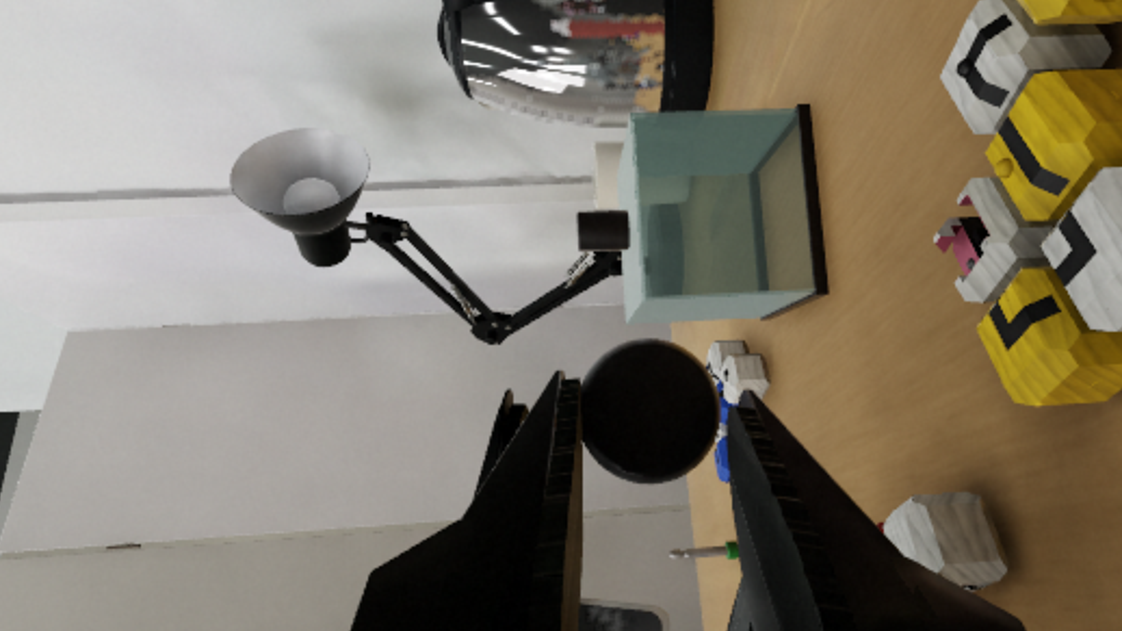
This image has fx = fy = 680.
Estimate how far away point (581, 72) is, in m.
0.582
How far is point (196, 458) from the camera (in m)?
1.186
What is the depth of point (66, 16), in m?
0.664
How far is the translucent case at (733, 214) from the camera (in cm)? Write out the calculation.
Real size ≈ 13.5 cm
Edges: (576, 223), (820, 210)
Size in the image = √((820 - 576)² + (223 - 210)²) = 244 px
Distance from the camera = focal length · real size / size in the image = 680 · 13.5 / 244 = 37.6 cm
